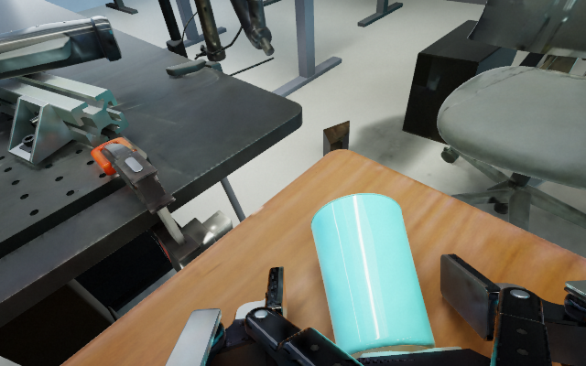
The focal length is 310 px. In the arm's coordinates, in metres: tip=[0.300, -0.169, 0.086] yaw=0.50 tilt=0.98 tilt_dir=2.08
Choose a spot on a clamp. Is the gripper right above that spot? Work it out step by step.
Clamp: pixel (173, 242)
Going straight down, the gripper lands at: (356, 276)
Gap right in the image ≈ -0.132 m
Gap up in the image ≈ 0.069 m
Image right, in the arm's axes = (cos(yaw), sin(yaw)) = (cos(0.50), sin(0.50)) = (0.878, 0.479)
Image up, in the arm's axes = (-sin(yaw), cos(yaw)) = (-0.479, 0.878)
Move = gap right * image right + gap up * image up = -0.132 * (0.878, 0.479) + 0.069 * (-0.479, 0.878) = (-0.149, -0.003) m
Target = tip + move = (0.300, -0.169) + (-0.149, -0.003) = (0.151, -0.172) m
Distance to move = sqrt((-0.149)^2 + (-0.003)^2) = 0.149 m
Lined up (within 0.02 m)? 0.149 >= 0.02, so no
